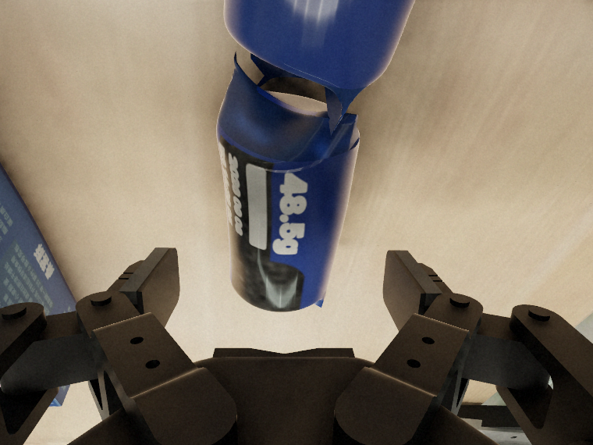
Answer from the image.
Out of the spot at (x=271, y=53) and the blue snack packet located at (x=268, y=268), the one further from the camera is the blue snack packet located at (x=268, y=268).
The distance from the camera to the spot at (x=280, y=372) is 7.8 cm.
As for the spot at (x=84, y=349) and the spot at (x=165, y=297), the farther away is the spot at (x=165, y=297).
The real-world distance between the blue snack packet located at (x=268, y=268) and the spot at (x=466, y=105) is approximately 9.7 cm.
The spot at (x=399, y=351) sits 7.6 cm from the camera.
By my estimate, the spot at (x=101, y=230) is 19.0 cm from the camera.
